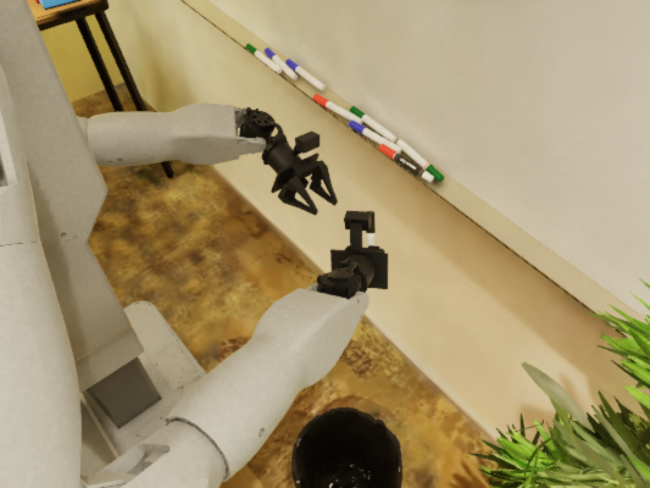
the potted palm plant at (583, 461)/the furniture at (79, 11) closer to camera: the potted palm plant
pixel (210, 409)/pixel (294, 33) closer to camera: pixel (210, 409)
pixel (72, 16)/pixel (357, 86) closer to camera: pixel (357, 86)
pixel (326, 342)/pixel (384, 453) closer to camera: pixel (326, 342)
